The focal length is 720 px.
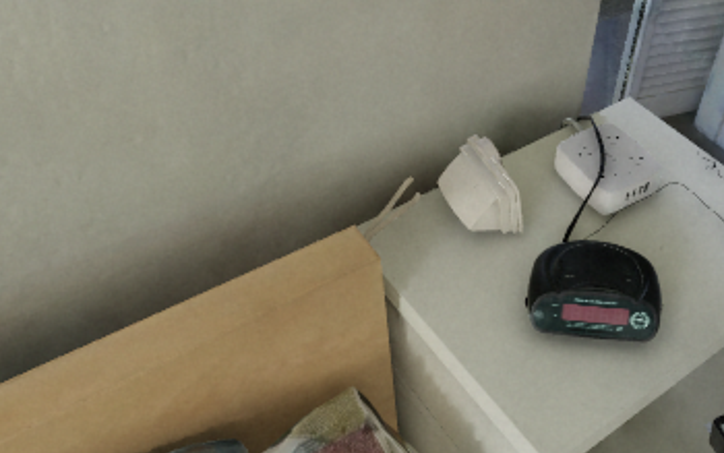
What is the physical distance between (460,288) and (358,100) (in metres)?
0.23

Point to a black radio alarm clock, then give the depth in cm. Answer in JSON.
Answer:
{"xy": [590, 269], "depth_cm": 70.8}

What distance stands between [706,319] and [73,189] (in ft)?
2.03

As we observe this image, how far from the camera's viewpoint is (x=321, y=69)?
2.456 feet

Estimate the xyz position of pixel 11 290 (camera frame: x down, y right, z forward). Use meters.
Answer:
(0.060, -0.306, 0.741)

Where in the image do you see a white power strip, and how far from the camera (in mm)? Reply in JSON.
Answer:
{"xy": [638, 168], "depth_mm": 823}

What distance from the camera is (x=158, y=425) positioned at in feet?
2.26

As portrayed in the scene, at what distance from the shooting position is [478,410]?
0.73m

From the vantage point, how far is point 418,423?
3.134ft

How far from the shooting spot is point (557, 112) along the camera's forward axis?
0.99 metres

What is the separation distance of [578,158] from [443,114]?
0.558 ft

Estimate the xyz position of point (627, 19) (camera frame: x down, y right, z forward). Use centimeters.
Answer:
(-70.1, 89.5, 234.2)

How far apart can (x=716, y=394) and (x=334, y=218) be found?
0.53 metres

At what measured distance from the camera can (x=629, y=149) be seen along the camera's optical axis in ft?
2.78

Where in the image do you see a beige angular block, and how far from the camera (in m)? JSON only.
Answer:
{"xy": [485, 189], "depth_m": 0.792}

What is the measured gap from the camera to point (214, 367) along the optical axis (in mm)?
677

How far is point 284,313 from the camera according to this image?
0.68 metres
